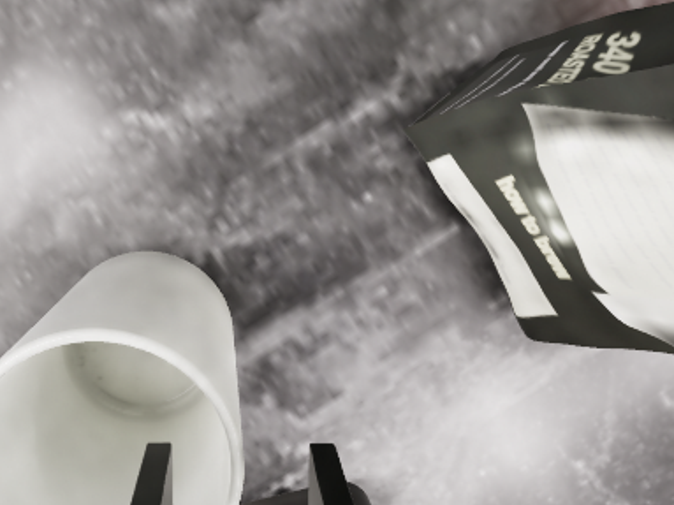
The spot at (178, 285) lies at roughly 7.1 inches from the camera.
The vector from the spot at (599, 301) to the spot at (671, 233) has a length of 1.9 inches.
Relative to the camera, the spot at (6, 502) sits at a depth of 5.7 inches.
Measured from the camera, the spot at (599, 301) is 8.4 inches away.
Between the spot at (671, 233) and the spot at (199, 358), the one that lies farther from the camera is the spot at (671, 233).
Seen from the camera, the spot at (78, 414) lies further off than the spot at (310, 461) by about 2.0 inches.
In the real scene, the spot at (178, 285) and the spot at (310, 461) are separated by 2.9 inches, point to point.
